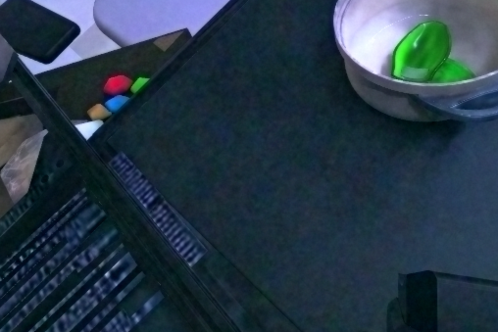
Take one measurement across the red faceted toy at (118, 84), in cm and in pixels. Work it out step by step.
Physical span ≈ 3.2 cm
Endpoints: (112, 95), (124, 75)
Span in pixels = √((124 - 112)² + (95 - 75)²) = 23 px
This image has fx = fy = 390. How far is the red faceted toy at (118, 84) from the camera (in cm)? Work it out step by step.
Distance from the camera = focal length · physical span / span in pixels = 390 · 3.2 / 23 = 54.3 cm
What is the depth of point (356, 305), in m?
0.233
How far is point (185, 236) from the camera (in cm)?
29.1
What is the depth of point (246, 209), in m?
0.285
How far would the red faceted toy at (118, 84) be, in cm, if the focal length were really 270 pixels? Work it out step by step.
Distance from the camera = focal length · physical span / span in pixels = 270 · 3.2 / 23 = 37.6 cm
